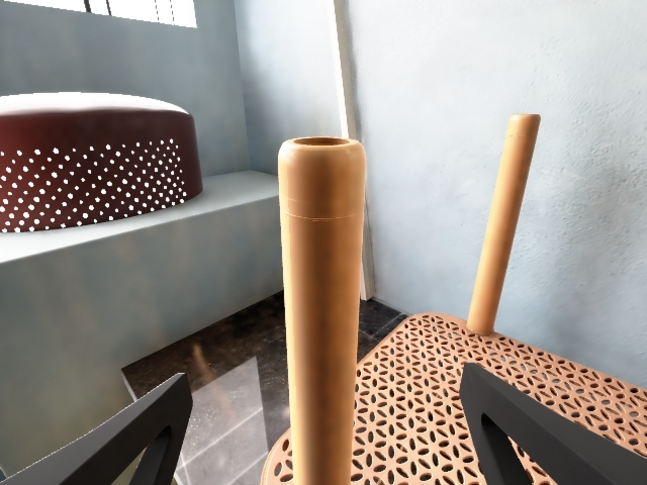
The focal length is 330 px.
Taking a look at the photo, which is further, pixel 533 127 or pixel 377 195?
pixel 377 195

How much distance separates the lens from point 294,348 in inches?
6.36

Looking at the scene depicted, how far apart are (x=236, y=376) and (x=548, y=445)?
65.4 centimetres

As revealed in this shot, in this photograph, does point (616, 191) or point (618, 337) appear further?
point (618, 337)

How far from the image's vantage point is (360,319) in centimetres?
80.6

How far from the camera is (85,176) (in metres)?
0.610

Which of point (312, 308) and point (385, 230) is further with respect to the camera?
point (385, 230)

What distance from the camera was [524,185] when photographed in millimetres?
454

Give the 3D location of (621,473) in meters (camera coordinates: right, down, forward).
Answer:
(0.049, 0.038, 0.054)

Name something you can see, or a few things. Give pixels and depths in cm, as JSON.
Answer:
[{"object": "maroon oval dome", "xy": [132, 156], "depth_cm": 65.3}]

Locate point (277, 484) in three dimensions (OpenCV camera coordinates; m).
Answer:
(-0.047, 0.246, 0.334)

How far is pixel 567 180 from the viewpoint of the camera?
1.704 feet

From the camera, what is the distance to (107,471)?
0.069 metres

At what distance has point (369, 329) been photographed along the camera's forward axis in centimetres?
77.0

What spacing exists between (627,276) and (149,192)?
0.867 m

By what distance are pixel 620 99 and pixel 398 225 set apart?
428 mm

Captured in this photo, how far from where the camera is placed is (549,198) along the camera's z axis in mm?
544

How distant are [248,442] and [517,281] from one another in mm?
549
